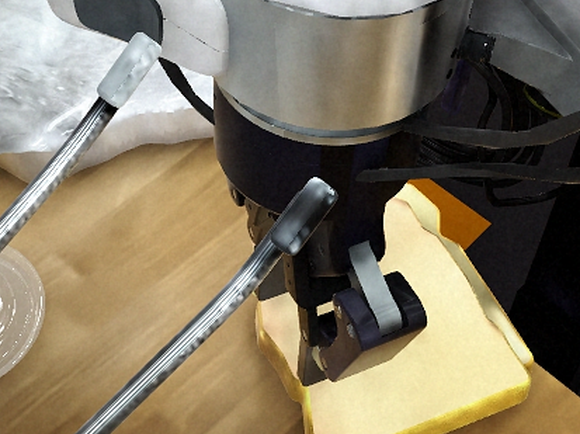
[request] Find the distance between point [455, 58] and the camera. Round it. Tell me briefly.
[reply] The range from the camera to point [455, 58] is 35 cm.
[request] distance from camera to point [114, 254]? Round it. Tell me briefly.
[reply] In camera coordinates, point [114, 254] has a depth of 61 cm.
[request] what depth is point [132, 239] at
Round it. Tell me briefly.
[reply] Along the camera's viewing axis, point [132, 239] is 61 cm out.
[request] So how far away from us is point [231, 82] in this picture? Round it. Tell me briefly.
[reply] Measured from the camera, point [231, 82] is 34 cm away.
[request] Which is closer to where the photo was taken from, point [524, 337] or point [10, 423]? Tell me briefly.
[reply] Of point [524, 337] and point [10, 423], the camera is closer to point [10, 423].
[request] How distant is point [132, 239] from point [455, 58]? Round it. Tell me briefly.
[reply] The distance of point [455, 58] from point [132, 239] is about 30 cm.
[request] Let me check the distance from point [114, 254] to point [356, 191]. Round it. Tell me briefly.
[reply] Measured point to point, point [114, 254] and point [356, 191] are 26 cm apart.
[request] From this vantage point, how far off is point [356, 191]? Round it. Tell me briefly.
[reply] In this image, the depth of point [356, 191] is roughly 38 cm.
